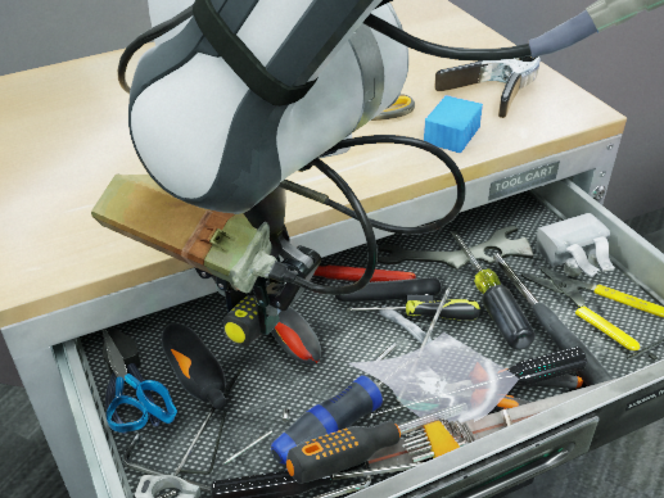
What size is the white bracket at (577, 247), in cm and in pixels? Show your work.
True size: about 7.0 cm
Edge pixels: (544, 258), (607, 239)
Size in pixels = sqrt((607 - 544)^2 + (258 - 239)^2) = 66 px
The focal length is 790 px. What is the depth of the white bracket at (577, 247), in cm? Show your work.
Depth = focal length * true size / size in pixels = 790 * 7.0 / 66 = 83.8 cm
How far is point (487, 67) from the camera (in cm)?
95.3
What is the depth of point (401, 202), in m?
0.825
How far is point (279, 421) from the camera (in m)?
0.750
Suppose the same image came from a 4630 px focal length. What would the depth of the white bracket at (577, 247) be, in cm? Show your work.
Depth = focal length * true size / size in pixels = 4630 * 7.0 / 66 = 491.1 cm
